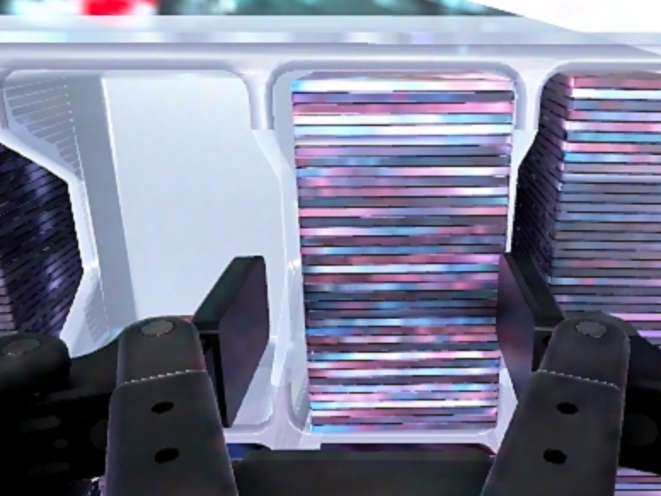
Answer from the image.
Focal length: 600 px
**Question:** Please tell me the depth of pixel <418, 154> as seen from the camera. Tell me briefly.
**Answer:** I'd say 13.2 centimeters.

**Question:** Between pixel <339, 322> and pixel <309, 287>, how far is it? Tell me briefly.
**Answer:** Best guess: 1.2 centimeters.

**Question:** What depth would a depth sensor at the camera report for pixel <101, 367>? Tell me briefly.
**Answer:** I'd say 10.0 centimeters.

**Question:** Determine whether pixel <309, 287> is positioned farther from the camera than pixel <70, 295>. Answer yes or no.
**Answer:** no

